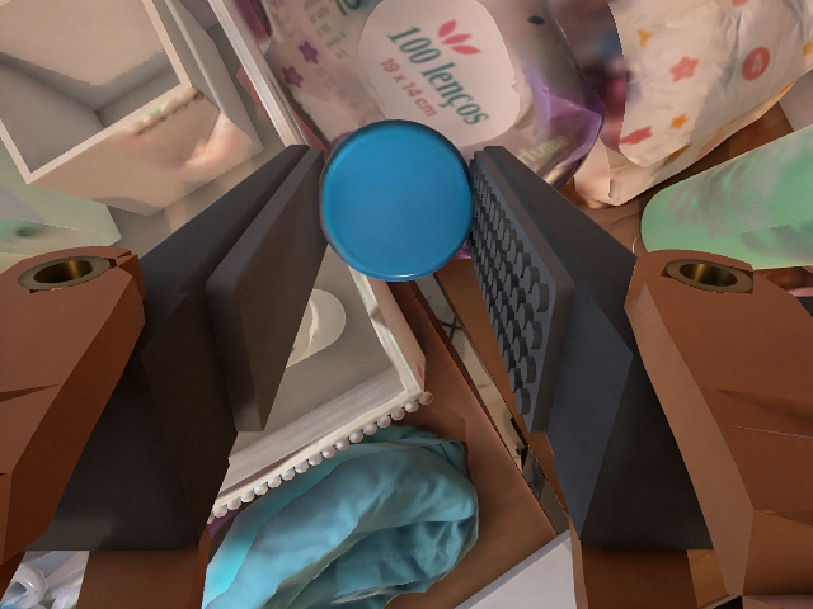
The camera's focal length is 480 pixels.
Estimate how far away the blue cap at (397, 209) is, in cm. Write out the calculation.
True size ~ 3.2 cm
Endpoints: (397, 119), (397, 281)
Size in pixels = 281 - 119 = 162 px
Depth = focal length * true size / size in pixels = 480 * 3.2 / 162 = 9.5 cm
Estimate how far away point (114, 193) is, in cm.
24.3
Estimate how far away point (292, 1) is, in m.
0.259
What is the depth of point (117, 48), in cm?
25.0
